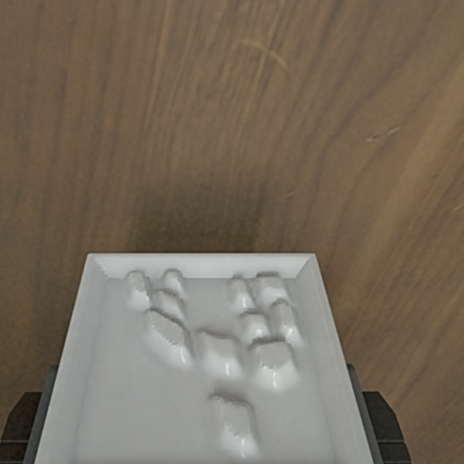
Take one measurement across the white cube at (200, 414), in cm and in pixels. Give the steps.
Physical size ≈ 5.3 cm
Edge pixels: (47, 414), (359, 414)
Apparent size = 359 − 47 = 312 px
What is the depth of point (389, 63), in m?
0.18
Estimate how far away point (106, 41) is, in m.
0.18
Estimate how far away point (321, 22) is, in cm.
17.1
